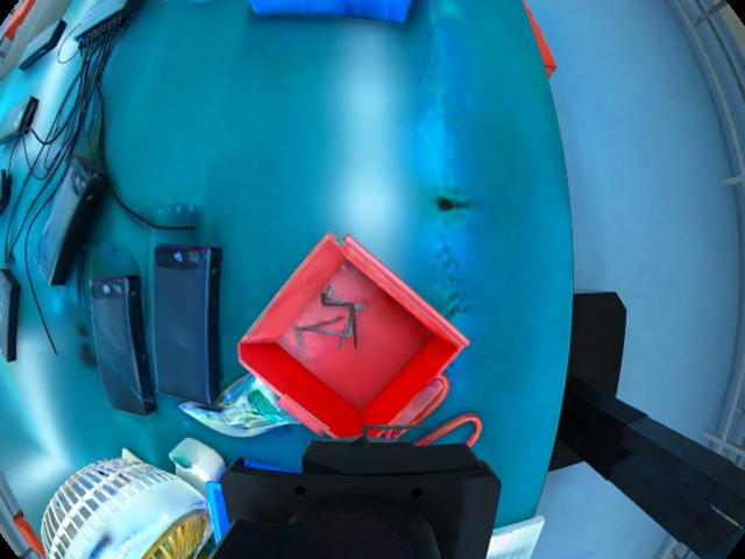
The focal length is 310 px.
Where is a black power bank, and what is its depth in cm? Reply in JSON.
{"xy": [110, 341], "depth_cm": 24.5}
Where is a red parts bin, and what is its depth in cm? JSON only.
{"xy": [293, 360], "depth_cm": 26.4}
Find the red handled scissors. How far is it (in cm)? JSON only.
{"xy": [440, 431], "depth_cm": 27.0}
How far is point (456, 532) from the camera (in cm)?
8.6
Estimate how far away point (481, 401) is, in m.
0.279
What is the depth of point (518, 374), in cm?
27.9
